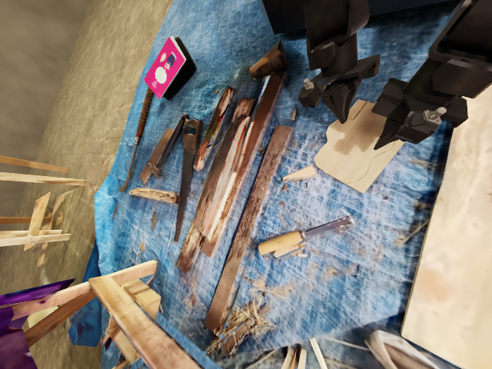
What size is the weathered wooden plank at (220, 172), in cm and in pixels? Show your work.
Real size ≈ 38.6 cm
Edge pixels: (199, 229), (242, 113)
Size in the image = √((242 - 199)² + (229 - 113)²) = 124 px
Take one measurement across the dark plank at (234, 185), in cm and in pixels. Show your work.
Real size ≈ 60.7 cm
Edge pixels: (206, 255), (281, 71)
Size in the image = √((281 - 206)² + (255 - 71)²) = 199 px
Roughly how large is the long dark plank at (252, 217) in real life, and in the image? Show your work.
Real size ≈ 60.7 cm
Edge pixels: (212, 331), (285, 126)
Size in the image = √((285 - 212)² + (331 - 126)²) = 218 px
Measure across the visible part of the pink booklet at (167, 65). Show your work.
Real size ≈ 21.8 cm
Edge pixels: (152, 91), (179, 46)
Size in the image = √((179 - 152)² + (91 - 46)²) = 52 px
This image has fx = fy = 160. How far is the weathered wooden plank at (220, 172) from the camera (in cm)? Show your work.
Depth = focal length × real size / size in the image = 160 × 38.6 / 124 = 49.8 cm
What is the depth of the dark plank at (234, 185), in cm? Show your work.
Depth = focal length × real size / size in the image = 160 × 60.7 / 199 = 48.8 cm
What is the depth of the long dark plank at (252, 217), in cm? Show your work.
Depth = focal length × real size / size in the image = 160 × 60.7 / 218 = 44.6 cm
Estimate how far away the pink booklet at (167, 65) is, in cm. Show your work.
Depth = focal length × real size / size in the image = 160 × 21.8 / 52 = 67.1 cm
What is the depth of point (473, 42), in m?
0.171
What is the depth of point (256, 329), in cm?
40.6
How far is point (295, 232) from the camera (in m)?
0.383
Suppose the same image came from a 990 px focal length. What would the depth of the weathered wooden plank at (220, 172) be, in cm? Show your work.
Depth = focal length × real size / size in the image = 990 × 38.6 / 124 = 308.2 cm
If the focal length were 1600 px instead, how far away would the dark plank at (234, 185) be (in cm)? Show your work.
Depth = focal length × real size / size in the image = 1600 × 60.7 / 199 = 488.0 cm
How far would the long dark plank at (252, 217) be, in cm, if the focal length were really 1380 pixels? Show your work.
Depth = focal length × real size / size in the image = 1380 × 60.7 / 218 = 384.2 cm
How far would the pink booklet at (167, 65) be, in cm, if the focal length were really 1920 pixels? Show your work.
Depth = focal length × real size / size in the image = 1920 × 21.8 / 52 = 804.9 cm
